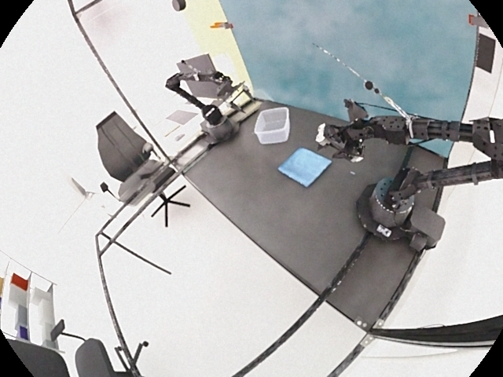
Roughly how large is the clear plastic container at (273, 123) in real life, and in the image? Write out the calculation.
Actual size ≈ 16.1 cm
Opposite edges: (255, 127), (289, 124)
Size in the image = √((289 - 255)² + (127 - 124)²) = 34 px
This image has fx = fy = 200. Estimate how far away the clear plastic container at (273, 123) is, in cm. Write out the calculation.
Distance from the camera = focal length × actual size / size in the image = 200 × 16.1 / 34 = 94.7 cm
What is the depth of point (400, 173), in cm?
41.9
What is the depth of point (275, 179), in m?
0.76
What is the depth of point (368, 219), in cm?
51.0
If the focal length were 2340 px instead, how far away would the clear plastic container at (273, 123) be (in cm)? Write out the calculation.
Distance from the camera = focal length × actual size / size in the image = 2340 × 16.1 / 34 = 1108.1 cm
